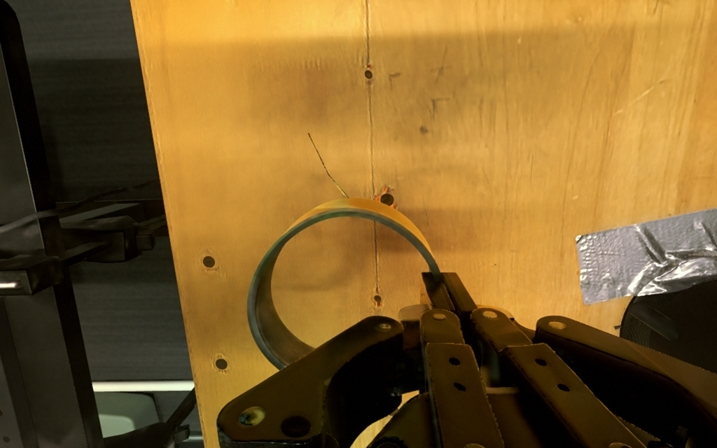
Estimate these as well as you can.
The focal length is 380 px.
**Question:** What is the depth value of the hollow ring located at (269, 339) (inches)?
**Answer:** Its depth is about 6.5 inches.

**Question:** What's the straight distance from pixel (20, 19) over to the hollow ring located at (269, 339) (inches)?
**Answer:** ~55.8 inches

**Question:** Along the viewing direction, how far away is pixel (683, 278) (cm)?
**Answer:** 24.3 centimeters, roughly.

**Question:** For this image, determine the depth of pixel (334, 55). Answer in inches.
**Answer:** It's 9.2 inches away.

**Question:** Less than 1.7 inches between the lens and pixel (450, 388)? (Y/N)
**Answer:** N

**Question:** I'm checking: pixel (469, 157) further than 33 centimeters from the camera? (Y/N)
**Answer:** N

